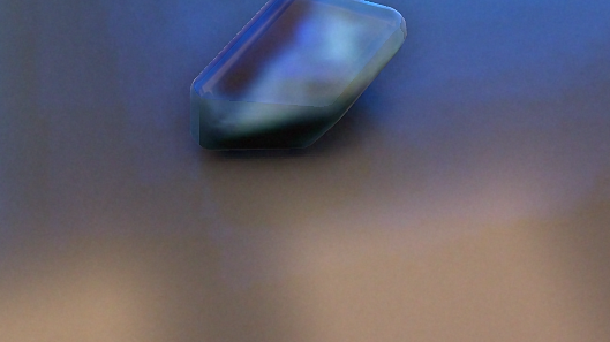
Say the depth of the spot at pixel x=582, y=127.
Around 15cm.
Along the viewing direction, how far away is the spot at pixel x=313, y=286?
Around 14cm.
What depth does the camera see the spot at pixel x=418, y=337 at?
Around 13cm.
